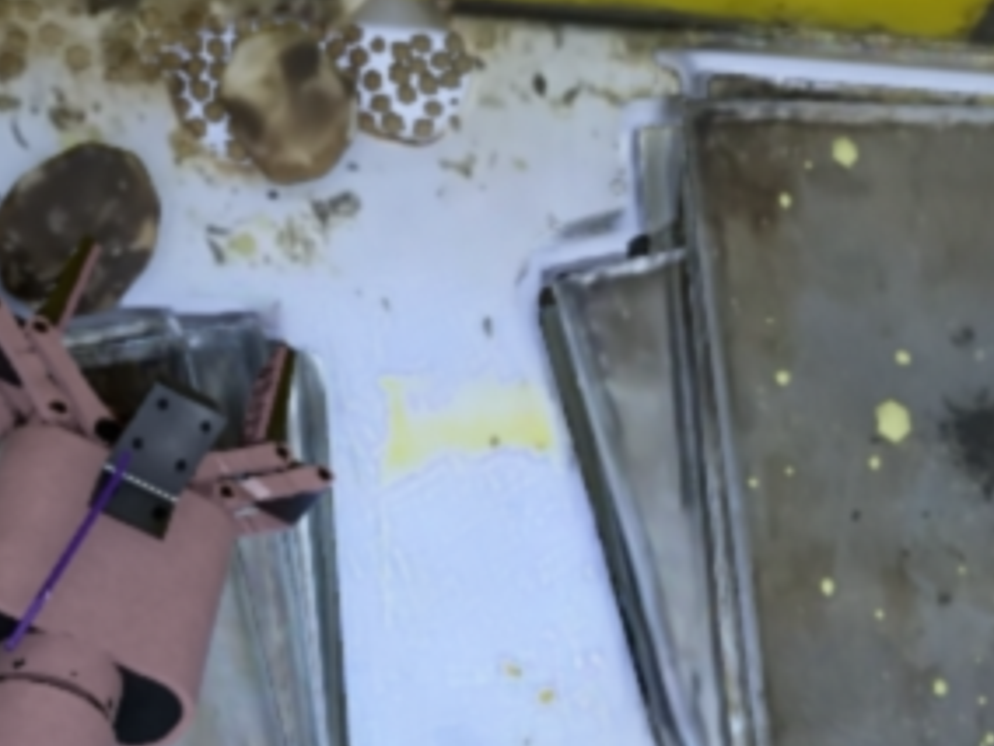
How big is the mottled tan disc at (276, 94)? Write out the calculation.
True size ~ 7.6 cm
Opposite edges: (231, 49), (339, 157)
Size in the image = sqrt((339 - 231)**2 + (157 - 49)**2) = 153 px
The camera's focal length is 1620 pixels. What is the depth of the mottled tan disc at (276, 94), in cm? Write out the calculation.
Depth = focal length * true size / size in the image = 1620 * 7.6 / 153 = 80.5 cm
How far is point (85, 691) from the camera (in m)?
0.48
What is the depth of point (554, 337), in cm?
80.8
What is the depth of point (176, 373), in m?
0.73
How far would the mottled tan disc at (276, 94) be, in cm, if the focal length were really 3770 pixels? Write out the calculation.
Depth = focal length * true size / size in the image = 3770 * 7.6 / 153 = 187.3 cm
